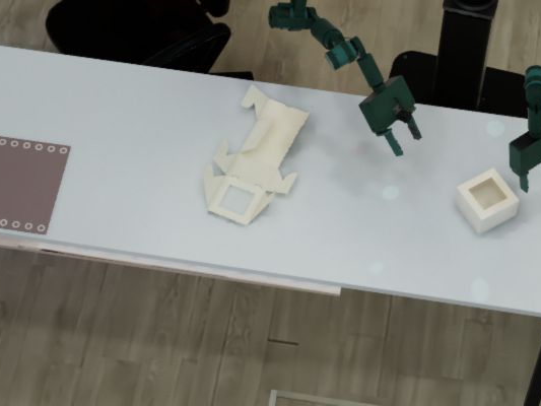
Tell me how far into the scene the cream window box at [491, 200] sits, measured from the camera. About 4.27 m
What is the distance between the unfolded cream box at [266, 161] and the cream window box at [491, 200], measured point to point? About 0.64 m
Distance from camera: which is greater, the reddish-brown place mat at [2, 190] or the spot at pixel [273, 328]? The spot at pixel [273, 328]
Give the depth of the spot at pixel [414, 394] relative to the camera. About 4.96 m
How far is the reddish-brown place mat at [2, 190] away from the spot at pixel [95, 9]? About 0.99 m
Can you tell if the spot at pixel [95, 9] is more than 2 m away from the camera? Yes
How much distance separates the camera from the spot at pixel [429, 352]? About 5.03 m
